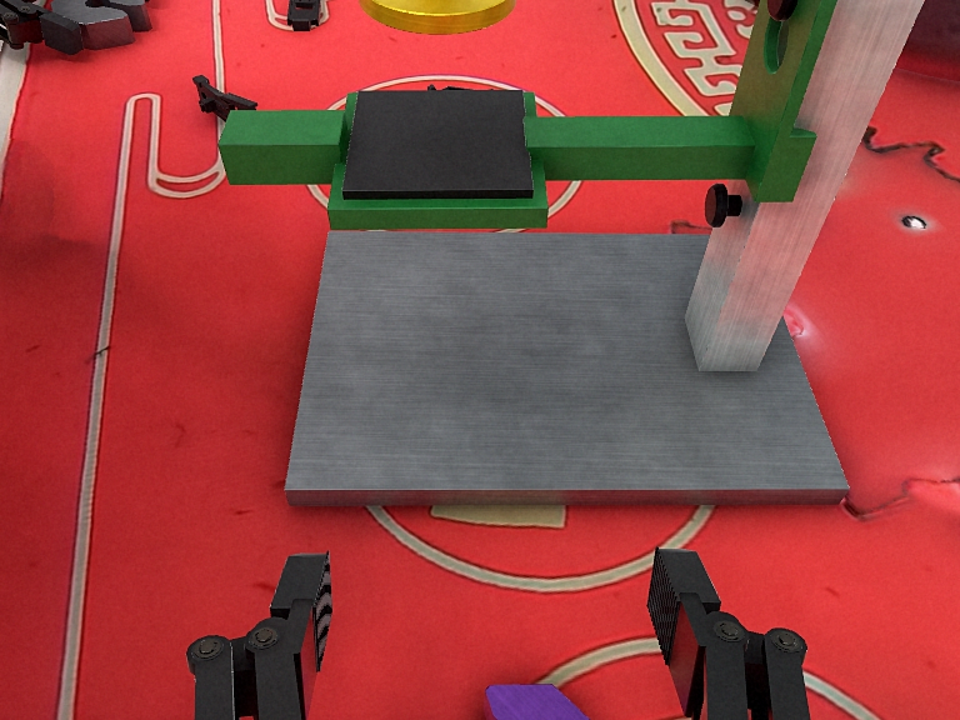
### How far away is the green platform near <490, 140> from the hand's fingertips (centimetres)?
It measures 12.3 cm.

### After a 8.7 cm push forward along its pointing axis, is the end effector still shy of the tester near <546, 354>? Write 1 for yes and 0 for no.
1

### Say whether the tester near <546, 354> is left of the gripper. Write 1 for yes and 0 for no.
0

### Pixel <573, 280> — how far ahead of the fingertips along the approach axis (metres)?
Pixel <573, 280>: 0.164 m.

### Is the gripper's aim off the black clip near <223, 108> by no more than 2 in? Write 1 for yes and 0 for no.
0

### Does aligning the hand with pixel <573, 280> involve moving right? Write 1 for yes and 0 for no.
1

